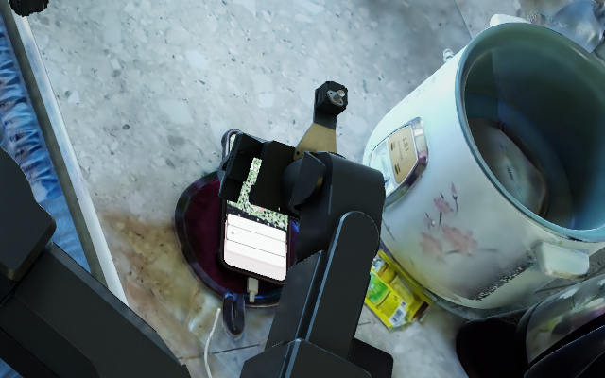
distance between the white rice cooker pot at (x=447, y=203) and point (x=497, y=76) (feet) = 0.7
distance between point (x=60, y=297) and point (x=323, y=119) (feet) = 1.3
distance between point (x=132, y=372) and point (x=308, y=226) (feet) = 0.9
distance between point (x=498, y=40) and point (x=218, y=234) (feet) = 1.2
